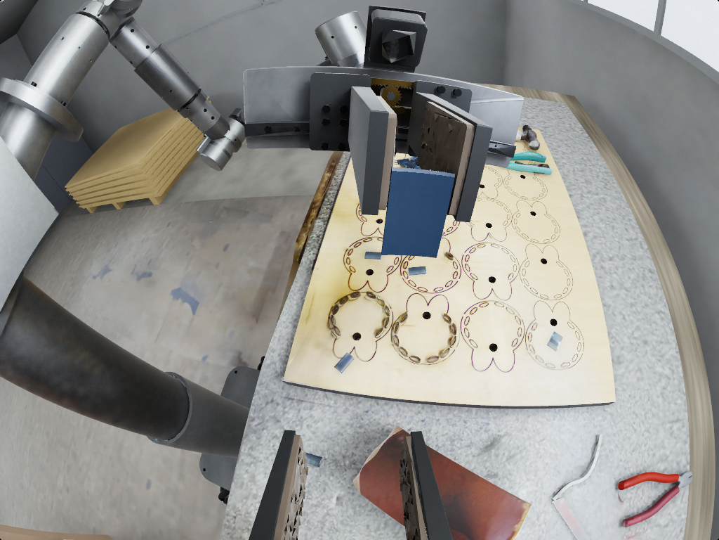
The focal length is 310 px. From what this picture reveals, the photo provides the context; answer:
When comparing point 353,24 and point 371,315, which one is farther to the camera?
point 371,315

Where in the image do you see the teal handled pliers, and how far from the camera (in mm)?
(524, 166), 487 mm

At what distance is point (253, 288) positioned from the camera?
1.715 m

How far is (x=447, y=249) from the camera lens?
42.5 cm

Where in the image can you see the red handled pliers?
(626,484)

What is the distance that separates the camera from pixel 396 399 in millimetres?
321

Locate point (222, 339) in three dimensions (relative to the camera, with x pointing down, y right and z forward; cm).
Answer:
(38.2, -75.0, 154.5)

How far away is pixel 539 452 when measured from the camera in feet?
0.867

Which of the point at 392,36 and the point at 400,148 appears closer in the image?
the point at 392,36

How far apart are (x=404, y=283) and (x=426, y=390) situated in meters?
0.144

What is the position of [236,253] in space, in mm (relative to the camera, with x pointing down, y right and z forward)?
(-108, -804, 1906)

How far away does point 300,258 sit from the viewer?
0.530 m

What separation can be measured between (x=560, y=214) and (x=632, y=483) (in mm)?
411

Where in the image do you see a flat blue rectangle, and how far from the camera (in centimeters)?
(431,195), 7.4 centimeters

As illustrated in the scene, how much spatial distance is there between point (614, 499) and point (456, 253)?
40.0cm

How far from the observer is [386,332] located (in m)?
0.368

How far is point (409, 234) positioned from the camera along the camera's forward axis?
81 millimetres

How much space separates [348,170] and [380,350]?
35.7 cm

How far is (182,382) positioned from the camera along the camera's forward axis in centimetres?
52.5

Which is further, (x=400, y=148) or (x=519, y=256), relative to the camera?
(x=519, y=256)
